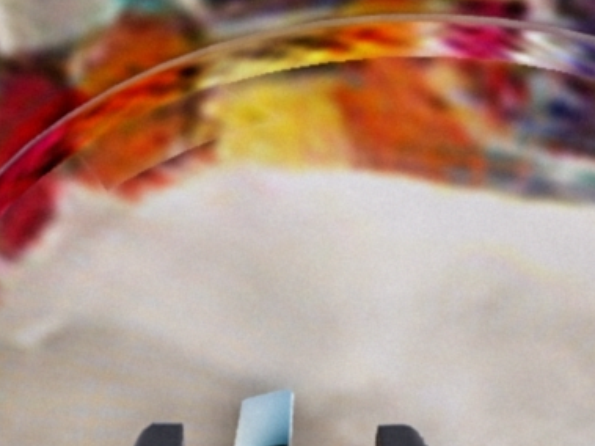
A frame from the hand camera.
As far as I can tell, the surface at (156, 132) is one hundred thirty-seven millimetres from the camera.
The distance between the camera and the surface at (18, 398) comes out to one hundred fifty-five millimetres.
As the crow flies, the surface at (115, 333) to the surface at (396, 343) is twenty-six millimetres.
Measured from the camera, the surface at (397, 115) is one hundred thirty-four millimetres away.
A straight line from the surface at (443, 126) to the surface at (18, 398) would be forty-nine millimetres long.
